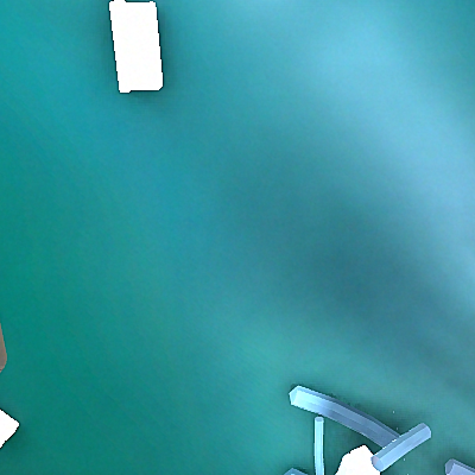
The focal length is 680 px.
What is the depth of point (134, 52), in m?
0.158
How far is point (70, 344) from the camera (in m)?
0.198
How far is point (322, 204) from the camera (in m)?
0.178
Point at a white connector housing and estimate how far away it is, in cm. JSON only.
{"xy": [145, 71], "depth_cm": 16.0}
